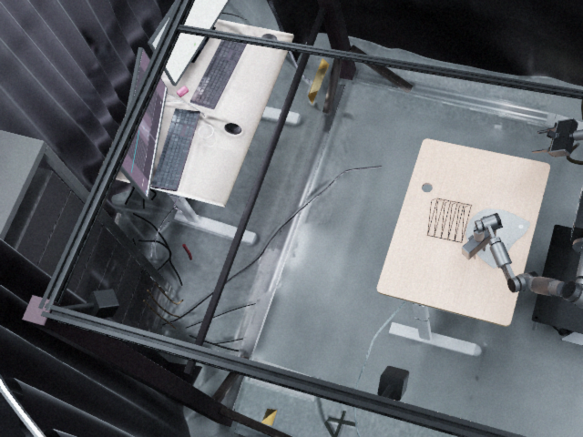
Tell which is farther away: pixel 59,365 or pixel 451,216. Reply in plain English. Probably pixel 451,216.
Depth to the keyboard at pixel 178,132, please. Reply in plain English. 424 centimetres.
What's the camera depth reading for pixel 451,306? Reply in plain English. I'd say 375 centimetres.
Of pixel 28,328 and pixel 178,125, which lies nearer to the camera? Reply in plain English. The closer one is pixel 28,328.
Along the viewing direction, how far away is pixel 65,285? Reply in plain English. It's roughly 261 centimetres from the lens.
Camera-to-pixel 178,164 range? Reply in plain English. Close to 419 centimetres.
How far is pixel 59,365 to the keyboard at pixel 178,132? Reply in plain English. The distance is about 162 centimetres.
